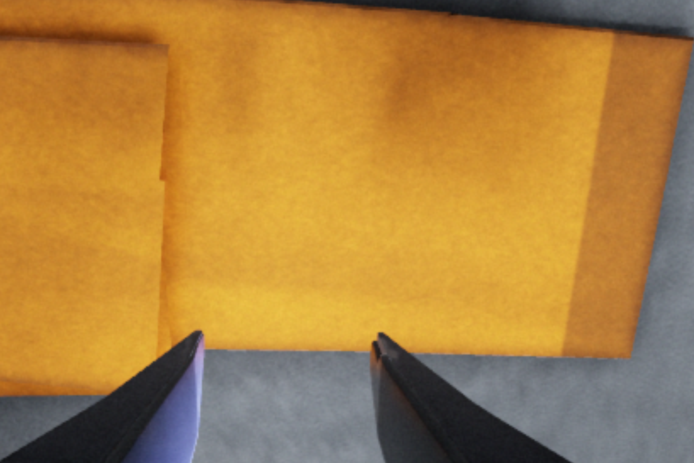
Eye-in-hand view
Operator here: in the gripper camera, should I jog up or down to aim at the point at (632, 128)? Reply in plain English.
In the picture, up.

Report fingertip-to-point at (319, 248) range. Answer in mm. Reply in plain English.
About 65 mm.

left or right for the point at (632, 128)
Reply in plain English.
Right, I think.

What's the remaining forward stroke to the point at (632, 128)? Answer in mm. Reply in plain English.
67 mm more.

